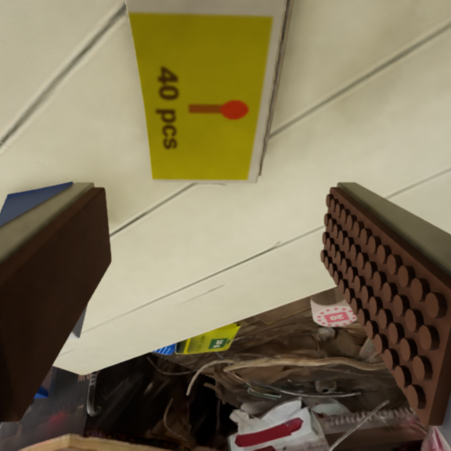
| horizontal and vertical end effector correction for the point at x=301, y=123 | 2.7 cm right, 2.2 cm up. |
| horizontal and vertical end effector correction for the point at x=228, y=277 | 0.7 cm right, 5.4 cm down. |
| horizontal and vertical end effector correction for the point at x=196, y=117 | 0.5 cm left, 2.5 cm up. |
| gripper advance to level with the point at x=301, y=123 | 2.8 cm. |
| approach-axis distance from the gripper tips to the point at x=196, y=117 | 1.0 cm. |
| measured depth of the point at x=228, y=277 | 19.2 cm. |
